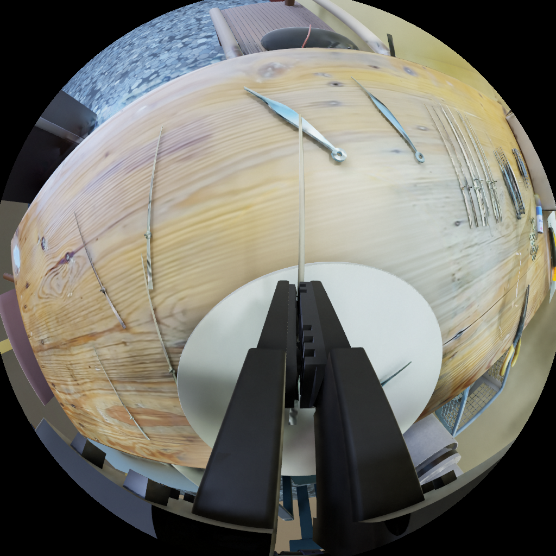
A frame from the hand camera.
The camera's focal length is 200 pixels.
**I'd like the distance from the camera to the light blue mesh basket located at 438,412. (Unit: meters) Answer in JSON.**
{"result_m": 0.486}

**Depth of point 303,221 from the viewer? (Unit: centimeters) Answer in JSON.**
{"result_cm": 6.1}

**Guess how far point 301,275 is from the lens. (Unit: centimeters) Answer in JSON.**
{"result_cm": 6.5}

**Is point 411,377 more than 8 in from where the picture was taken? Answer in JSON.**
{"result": false}

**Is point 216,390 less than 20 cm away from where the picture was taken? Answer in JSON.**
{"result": true}

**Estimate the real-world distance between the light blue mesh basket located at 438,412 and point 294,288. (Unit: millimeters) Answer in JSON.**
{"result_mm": 956}

